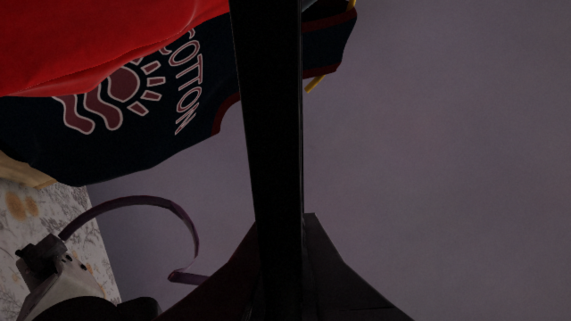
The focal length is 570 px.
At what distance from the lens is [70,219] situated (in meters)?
0.843

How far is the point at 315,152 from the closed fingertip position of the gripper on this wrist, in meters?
0.874

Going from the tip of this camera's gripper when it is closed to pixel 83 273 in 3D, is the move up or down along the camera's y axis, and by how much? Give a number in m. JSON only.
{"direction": "down", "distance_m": 0.069}

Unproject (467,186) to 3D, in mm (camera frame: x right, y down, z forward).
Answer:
(308, 45, 973)

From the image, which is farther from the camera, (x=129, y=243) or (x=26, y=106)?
(x=129, y=243)

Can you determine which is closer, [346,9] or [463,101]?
[346,9]

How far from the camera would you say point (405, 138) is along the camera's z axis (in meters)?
1.002

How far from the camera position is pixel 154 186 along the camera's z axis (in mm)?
1028

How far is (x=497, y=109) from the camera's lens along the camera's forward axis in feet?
3.271

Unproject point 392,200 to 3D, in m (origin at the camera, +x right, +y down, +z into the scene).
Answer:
(0.182, 0.068, 0.981)

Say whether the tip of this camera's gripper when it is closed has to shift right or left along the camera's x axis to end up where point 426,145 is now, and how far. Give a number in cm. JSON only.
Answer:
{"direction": "right", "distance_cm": 24.4}

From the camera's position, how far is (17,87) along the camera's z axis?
1.307 ft

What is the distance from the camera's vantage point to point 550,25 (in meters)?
1.020

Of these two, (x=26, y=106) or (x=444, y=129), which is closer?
(x=26, y=106)

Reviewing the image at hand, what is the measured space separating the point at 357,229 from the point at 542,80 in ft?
1.362

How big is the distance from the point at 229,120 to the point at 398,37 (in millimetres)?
343

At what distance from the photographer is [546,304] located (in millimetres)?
920

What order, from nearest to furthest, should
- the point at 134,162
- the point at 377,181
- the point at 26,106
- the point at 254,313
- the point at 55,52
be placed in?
the point at 254,313 < the point at 55,52 < the point at 26,106 < the point at 134,162 < the point at 377,181

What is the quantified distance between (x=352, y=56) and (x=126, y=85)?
48.7cm

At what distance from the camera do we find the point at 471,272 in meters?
0.942

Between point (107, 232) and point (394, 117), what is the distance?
1.799ft

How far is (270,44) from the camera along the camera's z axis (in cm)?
4.8

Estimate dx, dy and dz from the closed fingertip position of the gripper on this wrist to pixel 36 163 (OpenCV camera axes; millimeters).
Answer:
(-287, -7, 516)

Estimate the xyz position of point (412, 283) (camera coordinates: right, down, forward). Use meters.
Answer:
(0.210, 0.203, 0.948)

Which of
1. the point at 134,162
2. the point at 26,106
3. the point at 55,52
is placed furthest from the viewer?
the point at 134,162

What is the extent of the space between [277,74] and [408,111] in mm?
988

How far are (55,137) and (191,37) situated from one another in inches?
7.79
